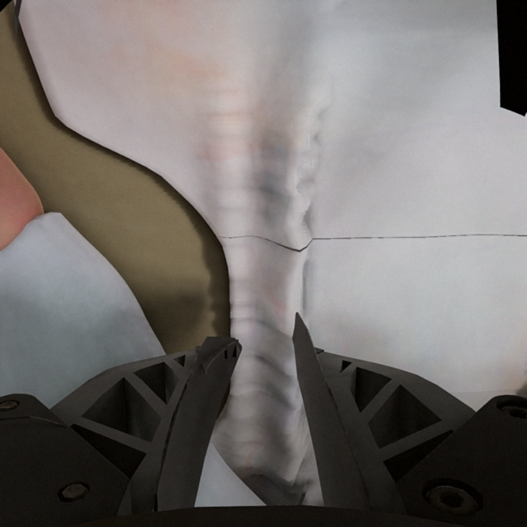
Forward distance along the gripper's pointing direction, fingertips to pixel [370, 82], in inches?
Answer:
About 0.6 in.
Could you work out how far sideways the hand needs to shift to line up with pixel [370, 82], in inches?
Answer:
1.1 in to the right.
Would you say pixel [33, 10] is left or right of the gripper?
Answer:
Left.
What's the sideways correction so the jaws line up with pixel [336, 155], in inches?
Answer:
0.8 in to the right.
